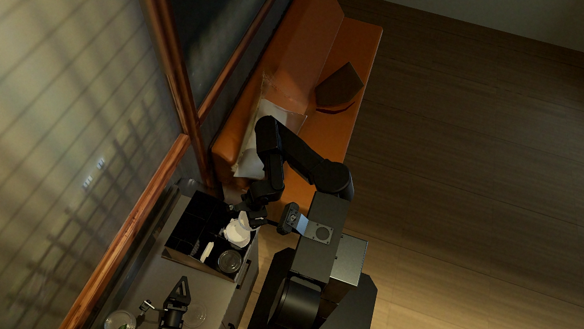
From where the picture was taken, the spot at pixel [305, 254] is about 103 cm away.
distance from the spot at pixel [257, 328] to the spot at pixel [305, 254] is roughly 107 cm
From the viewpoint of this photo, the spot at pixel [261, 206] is 129 cm away.
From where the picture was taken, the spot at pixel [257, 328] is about 189 cm away.
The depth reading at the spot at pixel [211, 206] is 156 cm.
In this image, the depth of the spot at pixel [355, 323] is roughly 194 cm.
